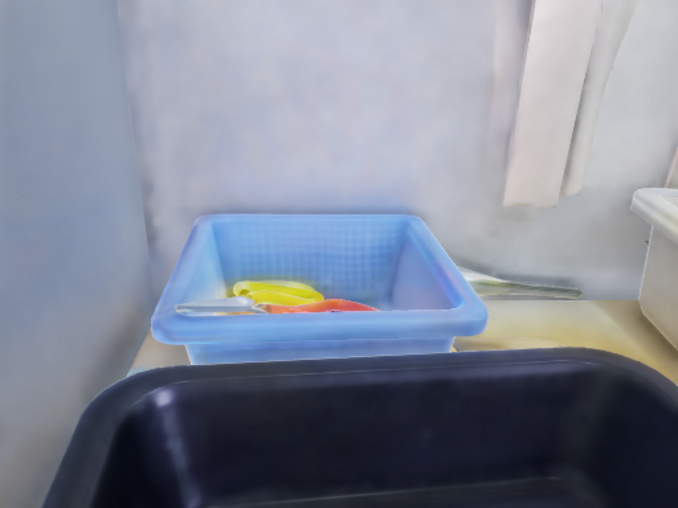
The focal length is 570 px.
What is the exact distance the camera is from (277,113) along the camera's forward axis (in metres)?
0.402

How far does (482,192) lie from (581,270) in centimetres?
11.8

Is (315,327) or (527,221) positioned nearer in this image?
(315,327)

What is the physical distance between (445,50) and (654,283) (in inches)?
8.74

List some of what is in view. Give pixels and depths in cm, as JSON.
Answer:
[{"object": "silver metal utensil", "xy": [491, 285], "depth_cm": 45.7}]

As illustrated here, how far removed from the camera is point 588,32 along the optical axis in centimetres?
36.5

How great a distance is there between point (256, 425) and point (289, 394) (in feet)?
0.062

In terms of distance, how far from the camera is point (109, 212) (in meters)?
0.351

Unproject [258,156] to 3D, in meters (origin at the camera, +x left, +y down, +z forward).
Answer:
(0.058, -0.071, 0.416)

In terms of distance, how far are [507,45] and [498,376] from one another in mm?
241

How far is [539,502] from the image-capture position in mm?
255

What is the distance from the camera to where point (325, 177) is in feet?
1.400

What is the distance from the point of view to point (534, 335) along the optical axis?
40.5 cm

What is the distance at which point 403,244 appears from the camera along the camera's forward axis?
0.429m

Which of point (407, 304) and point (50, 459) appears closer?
point (50, 459)

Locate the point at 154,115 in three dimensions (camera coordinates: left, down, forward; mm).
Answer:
(128, -96, 398)

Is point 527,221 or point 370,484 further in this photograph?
point 527,221

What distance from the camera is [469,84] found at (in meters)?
0.401
